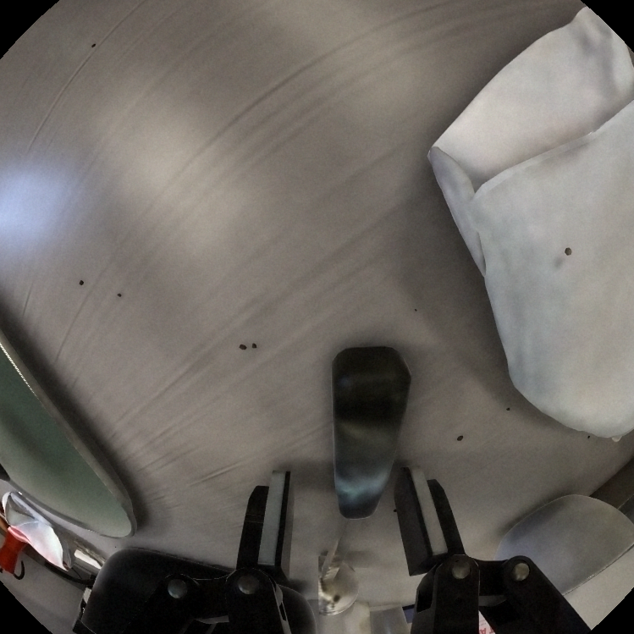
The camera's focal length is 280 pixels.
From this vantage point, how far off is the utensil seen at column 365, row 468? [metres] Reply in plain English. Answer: The depth of the utensil seen at column 365, row 468 is 0.074m.
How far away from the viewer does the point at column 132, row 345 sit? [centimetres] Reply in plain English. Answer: In camera coordinates, the point at column 132, row 345 has a depth of 7.5cm.
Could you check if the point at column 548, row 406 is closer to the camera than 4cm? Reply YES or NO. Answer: NO
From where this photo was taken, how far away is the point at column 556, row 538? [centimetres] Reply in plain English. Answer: The estimated depth of the point at column 556, row 538 from the camera is 9.2cm.
